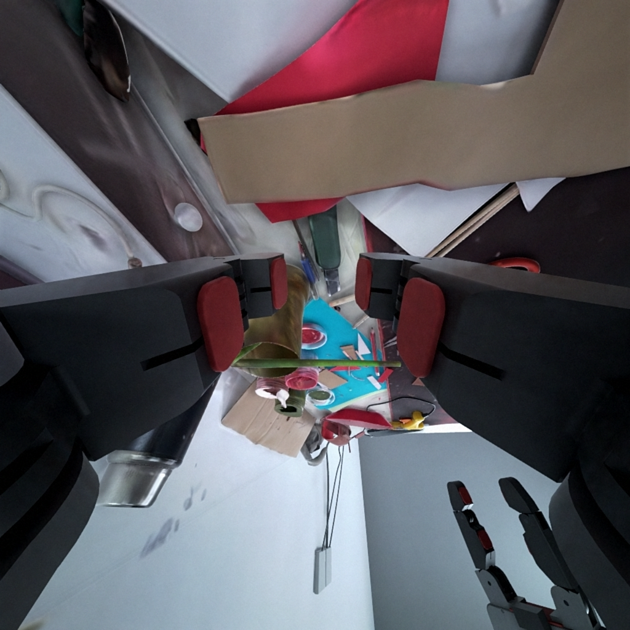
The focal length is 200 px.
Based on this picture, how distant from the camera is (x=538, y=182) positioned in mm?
161

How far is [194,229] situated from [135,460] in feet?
0.708

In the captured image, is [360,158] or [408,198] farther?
[408,198]

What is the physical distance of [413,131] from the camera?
0.116 meters

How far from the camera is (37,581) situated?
3.1 centimetres

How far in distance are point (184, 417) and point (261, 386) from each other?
5.64 inches

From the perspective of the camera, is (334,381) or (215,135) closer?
(215,135)

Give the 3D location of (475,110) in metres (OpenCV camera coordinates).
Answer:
(0.088, -0.112, 0.110)

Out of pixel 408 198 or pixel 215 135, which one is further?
pixel 408 198

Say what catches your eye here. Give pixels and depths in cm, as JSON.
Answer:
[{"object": "brown cardboard boat model", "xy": [333, 427], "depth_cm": 66.9}, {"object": "wooden skewer", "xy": [495, 202], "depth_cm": 17.4}, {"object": "green utility knife", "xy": [324, 246], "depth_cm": 20.8}, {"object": "brown cardboard cutout", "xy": [277, 155], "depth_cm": 12.3}]

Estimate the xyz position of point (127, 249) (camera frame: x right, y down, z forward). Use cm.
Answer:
(-11.4, -4.0, 12.3)

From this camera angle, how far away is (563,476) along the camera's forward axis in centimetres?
4.5

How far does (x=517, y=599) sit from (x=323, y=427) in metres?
0.473

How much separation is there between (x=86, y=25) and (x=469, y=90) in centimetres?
20.8

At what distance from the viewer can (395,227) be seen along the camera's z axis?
0.605 ft

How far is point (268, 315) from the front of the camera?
5.32 inches

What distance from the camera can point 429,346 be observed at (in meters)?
0.064

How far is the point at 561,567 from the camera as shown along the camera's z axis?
1.128ft
